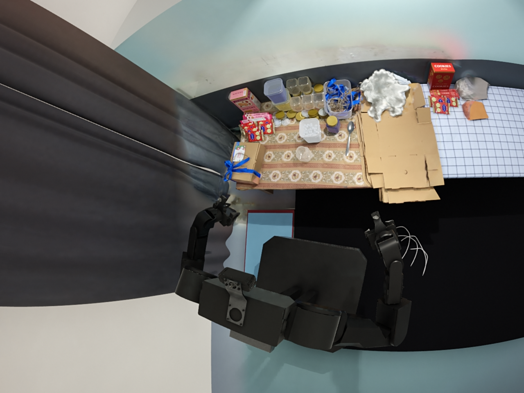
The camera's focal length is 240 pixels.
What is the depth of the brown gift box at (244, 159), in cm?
138.6
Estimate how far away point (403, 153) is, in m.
0.992
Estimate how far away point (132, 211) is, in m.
1.044
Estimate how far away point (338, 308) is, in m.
1.113
